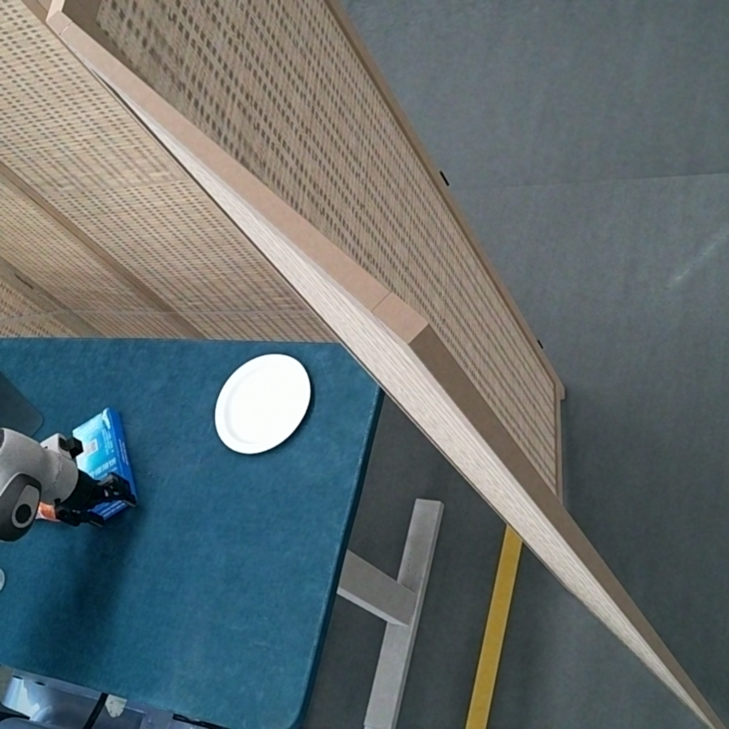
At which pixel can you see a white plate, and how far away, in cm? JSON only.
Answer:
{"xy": [254, 390], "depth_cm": 175.4}

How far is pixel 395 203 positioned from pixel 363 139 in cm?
12.6

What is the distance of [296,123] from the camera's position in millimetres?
1131

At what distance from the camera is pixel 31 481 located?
1.489 meters

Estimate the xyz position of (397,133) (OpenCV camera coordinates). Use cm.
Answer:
(5.4, -37.6, 146.7)

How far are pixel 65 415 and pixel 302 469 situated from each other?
63.3 centimetres

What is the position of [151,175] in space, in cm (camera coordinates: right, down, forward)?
(-44.5, -39.5, 188.1)

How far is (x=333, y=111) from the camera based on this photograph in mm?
1243

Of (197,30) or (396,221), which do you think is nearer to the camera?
(197,30)

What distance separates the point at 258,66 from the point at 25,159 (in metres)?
1.062

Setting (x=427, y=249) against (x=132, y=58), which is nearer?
(x=132, y=58)

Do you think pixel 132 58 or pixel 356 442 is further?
pixel 356 442

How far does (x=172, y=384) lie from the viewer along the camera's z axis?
1.858 metres

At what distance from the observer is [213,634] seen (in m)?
1.548

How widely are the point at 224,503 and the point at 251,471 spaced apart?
0.251ft

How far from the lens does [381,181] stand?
1.369m

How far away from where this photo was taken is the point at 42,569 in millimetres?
1779

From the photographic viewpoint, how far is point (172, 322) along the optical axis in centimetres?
255.5
